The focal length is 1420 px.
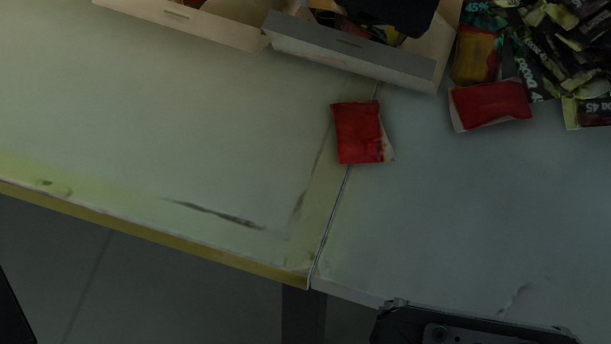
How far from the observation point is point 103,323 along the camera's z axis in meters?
1.773

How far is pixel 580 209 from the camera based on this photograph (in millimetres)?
1031

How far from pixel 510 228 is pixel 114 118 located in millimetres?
304

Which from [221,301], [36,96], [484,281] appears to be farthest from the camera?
[221,301]

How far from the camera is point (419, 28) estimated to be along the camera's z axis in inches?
36.30

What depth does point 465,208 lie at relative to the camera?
1030mm

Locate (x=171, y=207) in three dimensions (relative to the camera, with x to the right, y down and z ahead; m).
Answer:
(-0.097, 0.026, 1.025)

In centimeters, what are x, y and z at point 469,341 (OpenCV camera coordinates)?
(7.1, 7.3, 60.9)

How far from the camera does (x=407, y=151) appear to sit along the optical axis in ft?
3.447

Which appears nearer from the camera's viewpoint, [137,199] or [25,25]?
[137,199]

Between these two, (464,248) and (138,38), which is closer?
(464,248)

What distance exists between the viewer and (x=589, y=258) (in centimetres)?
101.3

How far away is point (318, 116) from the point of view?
3.489 feet

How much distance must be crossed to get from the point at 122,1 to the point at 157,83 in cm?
7.6

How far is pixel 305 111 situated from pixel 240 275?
2.519ft

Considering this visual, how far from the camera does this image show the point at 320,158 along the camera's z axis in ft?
3.433

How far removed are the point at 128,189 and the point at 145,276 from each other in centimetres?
78.6
